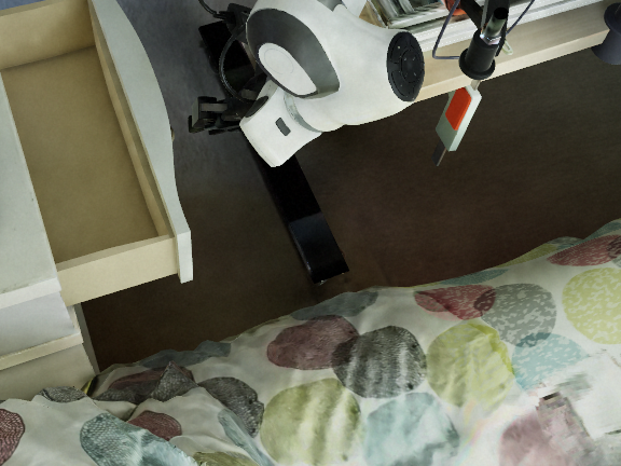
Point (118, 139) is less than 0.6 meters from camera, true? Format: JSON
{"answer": false}
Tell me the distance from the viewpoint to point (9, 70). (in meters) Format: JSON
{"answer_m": 1.237}
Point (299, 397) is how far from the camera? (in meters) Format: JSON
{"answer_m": 1.169}
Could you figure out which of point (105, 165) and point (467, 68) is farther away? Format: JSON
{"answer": "point (105, 165)"}
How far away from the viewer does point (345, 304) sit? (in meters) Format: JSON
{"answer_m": 1.342}
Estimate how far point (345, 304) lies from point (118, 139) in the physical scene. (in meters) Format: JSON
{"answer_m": 0.421}
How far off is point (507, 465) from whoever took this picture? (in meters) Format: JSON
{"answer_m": 1.164}
